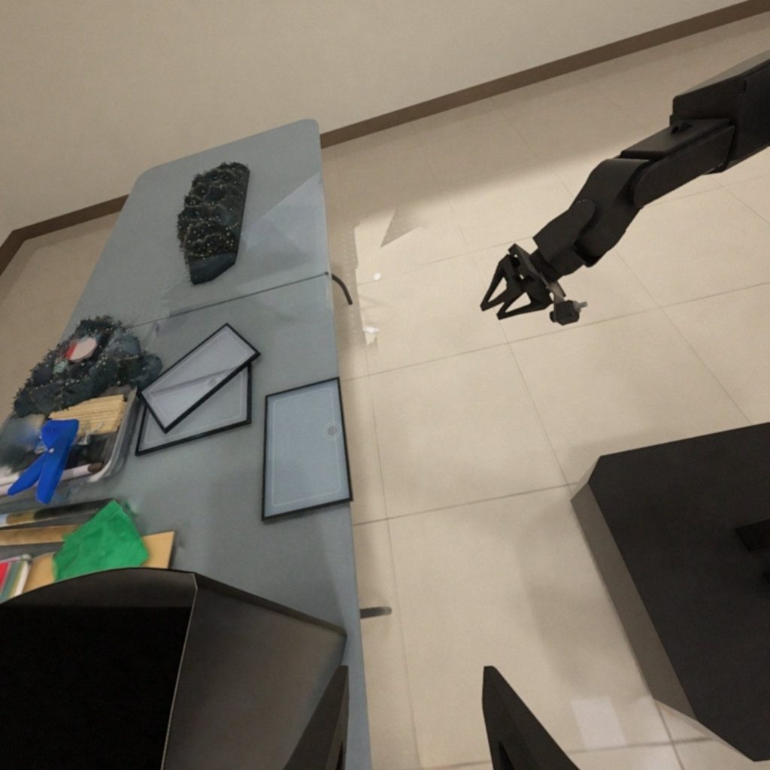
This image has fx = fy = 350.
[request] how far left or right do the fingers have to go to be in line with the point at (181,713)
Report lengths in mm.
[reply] left 112
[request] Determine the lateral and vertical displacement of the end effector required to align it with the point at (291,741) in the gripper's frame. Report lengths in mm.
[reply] left 89, then down 251
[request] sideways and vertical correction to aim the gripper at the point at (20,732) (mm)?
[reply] left 235, then down 149
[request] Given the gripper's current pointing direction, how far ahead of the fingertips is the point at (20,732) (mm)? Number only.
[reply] 95
